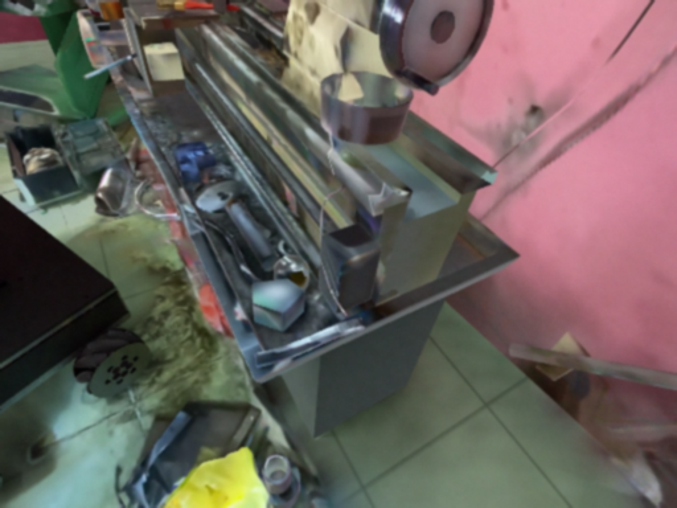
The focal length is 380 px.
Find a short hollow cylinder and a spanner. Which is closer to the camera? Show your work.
Short hollow cylinder: pixel (374, 118), depth ≈ 38.8 cm
Spanner: pixel (321, 338), depth ≈ 48.0 cm
Compare the depths: 38.8 < 48.0
Closer: short hollow cylinder
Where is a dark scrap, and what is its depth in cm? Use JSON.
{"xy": [208, 426], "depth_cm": 88.4}
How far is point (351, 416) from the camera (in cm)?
97.3
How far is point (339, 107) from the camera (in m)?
0.390
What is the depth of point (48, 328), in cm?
80.9
